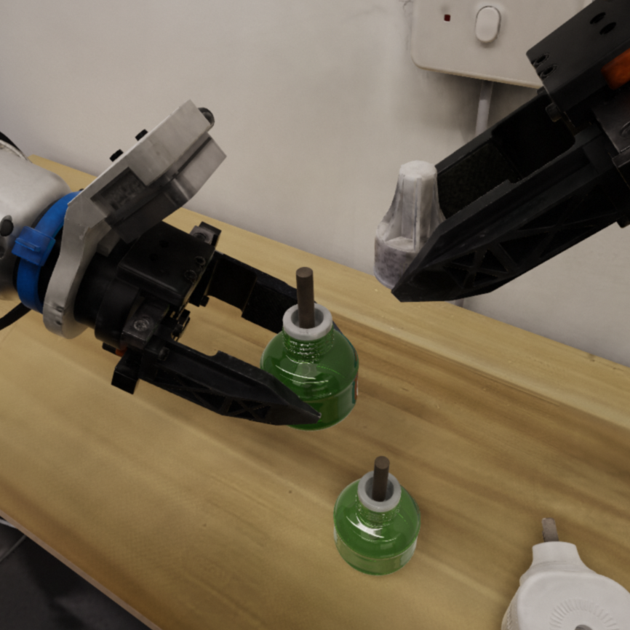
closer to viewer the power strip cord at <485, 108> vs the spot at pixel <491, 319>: The power strip cord at <485, 108>.
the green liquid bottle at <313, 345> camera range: 10.0 inches.
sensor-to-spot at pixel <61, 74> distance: 22.6 inches.
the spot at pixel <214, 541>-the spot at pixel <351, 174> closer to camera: The spot at pixel <214, 541>.
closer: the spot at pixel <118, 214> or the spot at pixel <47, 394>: The spot at pixel <118, 214>.
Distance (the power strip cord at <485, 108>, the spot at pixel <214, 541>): 11.5 inches.
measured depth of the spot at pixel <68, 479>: 14.3 inches.
